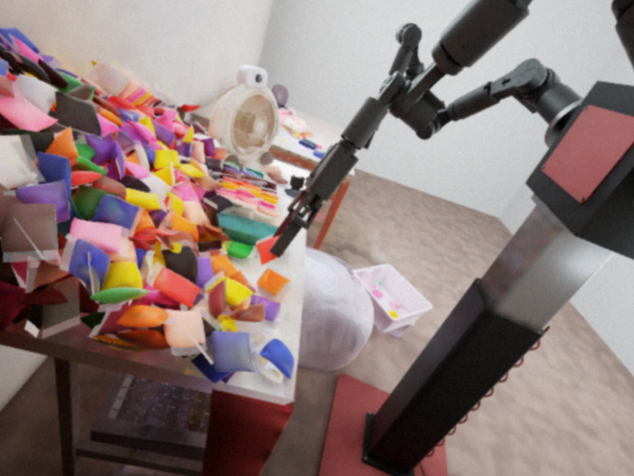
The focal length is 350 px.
distance between the surface at x=414, y=404 and the white plastic basket at x=399, y=292 = 0.862 m
the red bag at x=266, y=243 depth value = 0.689 m
the white plastic basket at x=399, y=292 or the surface at x=428, y=78 nearer camera = the surface at x=428, y=78
the white desk fan at x=233, y=128 camera range = 0.984 m
